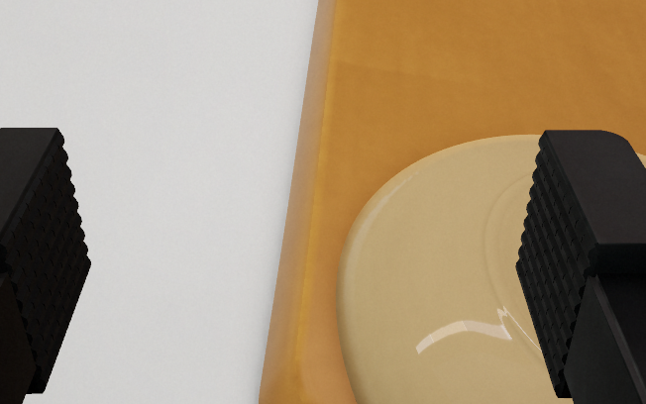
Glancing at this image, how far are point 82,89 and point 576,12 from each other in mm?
243

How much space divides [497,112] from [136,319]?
0.167m

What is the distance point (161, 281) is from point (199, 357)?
0.030m

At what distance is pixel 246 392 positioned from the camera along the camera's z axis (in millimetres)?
225

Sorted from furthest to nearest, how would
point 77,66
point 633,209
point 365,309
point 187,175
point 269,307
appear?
point 77,66 > point 187,175 > point 269,307 > point 365,309 > point 633,209

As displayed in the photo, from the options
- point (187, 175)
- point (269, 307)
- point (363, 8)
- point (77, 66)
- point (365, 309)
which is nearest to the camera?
point (365, 309)

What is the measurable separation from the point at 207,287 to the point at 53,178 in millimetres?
176

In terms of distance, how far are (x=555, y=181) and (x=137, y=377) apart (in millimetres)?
175

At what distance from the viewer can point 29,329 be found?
68 mm

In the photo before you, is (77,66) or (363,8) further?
(363,8)

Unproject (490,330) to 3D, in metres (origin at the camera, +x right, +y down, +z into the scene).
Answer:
(0.044, 0.033, 0.204)

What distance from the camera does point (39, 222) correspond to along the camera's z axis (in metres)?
0.070

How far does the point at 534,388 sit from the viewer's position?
0.193m

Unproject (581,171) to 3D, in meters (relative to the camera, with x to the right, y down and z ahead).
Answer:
(0.023, -0.003, 0.070)

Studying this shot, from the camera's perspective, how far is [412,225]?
232 mm

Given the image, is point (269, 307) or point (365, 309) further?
point (269, 307)

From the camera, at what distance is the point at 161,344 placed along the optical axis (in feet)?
0.753

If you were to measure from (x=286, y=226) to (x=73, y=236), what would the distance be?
0.609 feet

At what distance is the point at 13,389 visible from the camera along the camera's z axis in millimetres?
65

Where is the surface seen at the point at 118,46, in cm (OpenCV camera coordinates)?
(-8.5, -6.5, 32.3)

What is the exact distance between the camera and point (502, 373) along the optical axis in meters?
0.195

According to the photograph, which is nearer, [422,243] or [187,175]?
[422,243]

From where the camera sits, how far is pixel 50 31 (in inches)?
12.59
